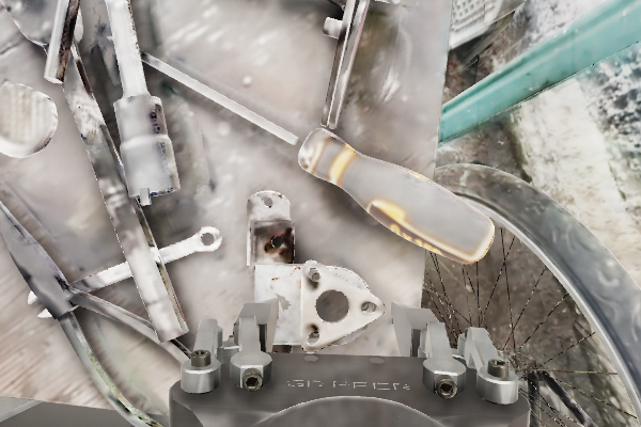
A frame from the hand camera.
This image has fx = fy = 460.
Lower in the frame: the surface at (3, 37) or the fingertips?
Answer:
the fingertips
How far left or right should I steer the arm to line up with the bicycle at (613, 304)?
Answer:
right by 0.276 m
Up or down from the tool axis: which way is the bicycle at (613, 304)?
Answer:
down
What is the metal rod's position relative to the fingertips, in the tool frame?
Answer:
right by 0.002 m, up by 0.111 m and forward by 0.015 m
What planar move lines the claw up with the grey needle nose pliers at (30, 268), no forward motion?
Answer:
left by 0.173 m and up by 0.013 m
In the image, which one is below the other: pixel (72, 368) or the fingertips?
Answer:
pixel (72, 368)
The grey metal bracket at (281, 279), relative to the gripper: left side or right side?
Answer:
left
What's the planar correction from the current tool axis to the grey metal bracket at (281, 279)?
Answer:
left by 0.027 m and up by 0.012 m
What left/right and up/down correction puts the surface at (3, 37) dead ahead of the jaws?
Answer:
left by 0.197 m and up by 0.148 m
